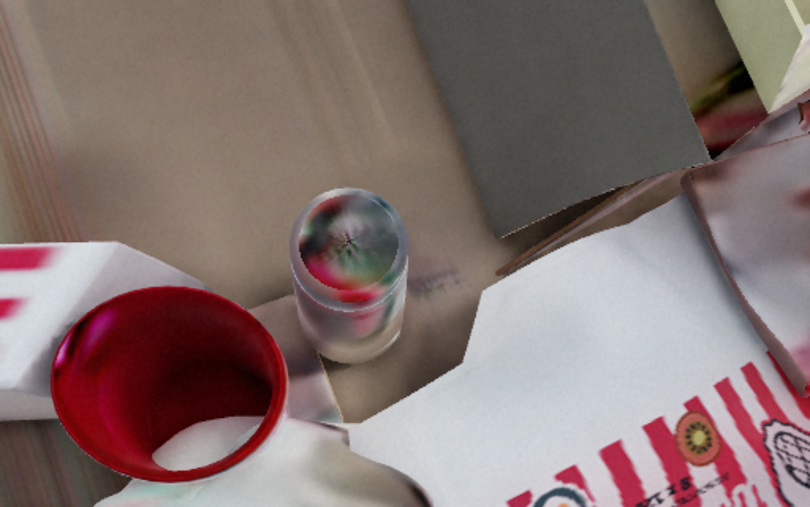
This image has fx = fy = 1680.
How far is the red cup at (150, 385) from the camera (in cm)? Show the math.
Physical span ≈ 11.7 cm
Endpoints: (50, 390), (287, 380)
Apparent span = sqrt((287 - 50)^2 + (390 - 380)^2) = 237 px
Depth = focal length * physical span / apparent span = 1680 * 11.7 / 237 = 82.9 cm
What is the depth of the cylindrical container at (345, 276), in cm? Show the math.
Physical span ≈ 5.6 cm
Endpoints: (293, 276), (406, 276)
Apparent span = 406 - 293 = 113 px
Depth = focal length * physical span / apparent span = 1680 * 5.6 / 113 = 83.3 cm
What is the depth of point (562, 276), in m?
0.906
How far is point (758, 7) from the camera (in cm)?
77.1
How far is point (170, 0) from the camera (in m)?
1.013
